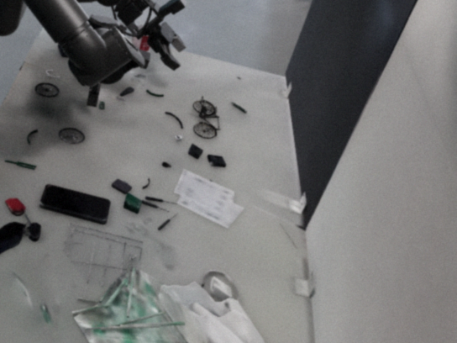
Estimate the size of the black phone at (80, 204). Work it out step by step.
True size ≈ 15.8 cm
Endpoints: (42, 195), (109, 212)
Size in pixels = √((109 - 42)² + (212 - 195)²) = 69 px
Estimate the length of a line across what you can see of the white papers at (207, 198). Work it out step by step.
True size ≈ 17.6 cm
Endpoints: (177, 183), (239, 214)
Size in pixels = √((239 - 177)² + (214 - 183)²) = 69 px
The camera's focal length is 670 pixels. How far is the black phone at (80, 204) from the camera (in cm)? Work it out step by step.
Depth = focal length × true size / size in pixels = 670 × 15.8 / 69 = 153.4 cm
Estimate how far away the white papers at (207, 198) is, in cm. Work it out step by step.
Depth = focal length × true size / size in pixels = 670 × 17.6 / 69 = 170.9 cm
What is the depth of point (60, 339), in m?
1.263
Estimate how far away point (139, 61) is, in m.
1.430
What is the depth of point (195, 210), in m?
1.651
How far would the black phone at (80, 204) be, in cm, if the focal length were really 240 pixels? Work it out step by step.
Depth = focal length × true size / size in pixels = 240 × 15.8 / 69 = 55.0 cm
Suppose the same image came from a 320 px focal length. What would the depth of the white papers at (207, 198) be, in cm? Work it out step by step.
Depth = focal length × true size / size in pixels = 320 × 17.6 / 69 = 81.6 cm
